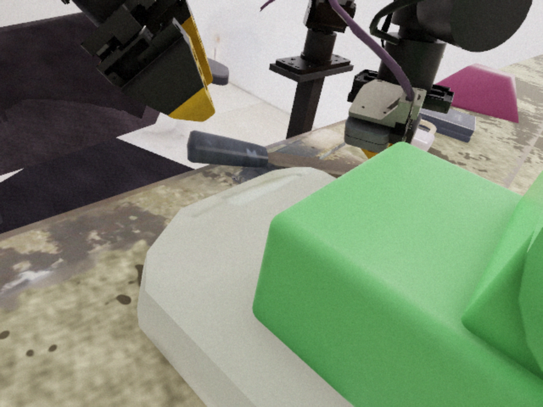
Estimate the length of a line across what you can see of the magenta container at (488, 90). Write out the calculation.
True size ≈ 14.3 cm
Edge pixels: (443, 79), (516, 98)
Size in the image = √((516 - 443)² + (98 - 79)²) = 75 px
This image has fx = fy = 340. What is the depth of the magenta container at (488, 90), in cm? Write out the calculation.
Distance = focal length × true size / size in the image = 340 × 14.3 / 75 = 64.8 cm
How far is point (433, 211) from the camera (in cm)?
16.8
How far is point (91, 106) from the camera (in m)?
1.063
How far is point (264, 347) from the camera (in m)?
0.176
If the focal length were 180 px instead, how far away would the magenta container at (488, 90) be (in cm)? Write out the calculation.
Distance = focal length × true size / size in the image = 180 × 14.3 / 75 = 34.3 cm
